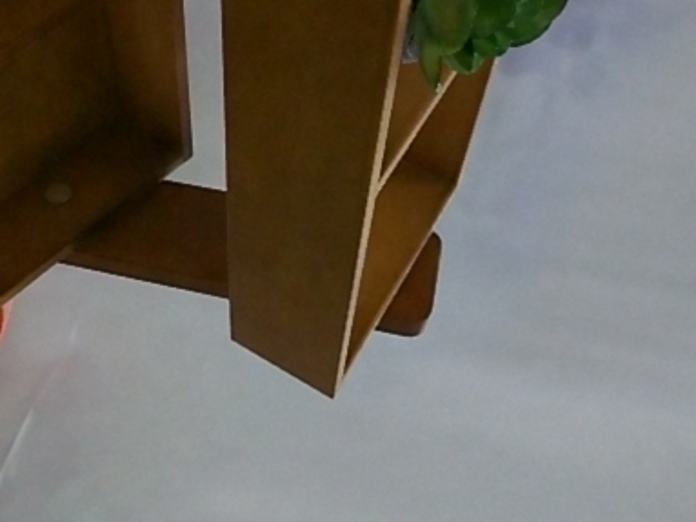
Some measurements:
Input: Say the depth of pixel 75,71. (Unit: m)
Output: 0.407 m
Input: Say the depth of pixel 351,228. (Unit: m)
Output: 0.293 m
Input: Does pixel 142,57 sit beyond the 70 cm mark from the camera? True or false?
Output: false
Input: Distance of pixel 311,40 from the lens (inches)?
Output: 9.4 in
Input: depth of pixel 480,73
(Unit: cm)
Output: 39.0 cm
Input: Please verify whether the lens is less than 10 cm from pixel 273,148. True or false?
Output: false
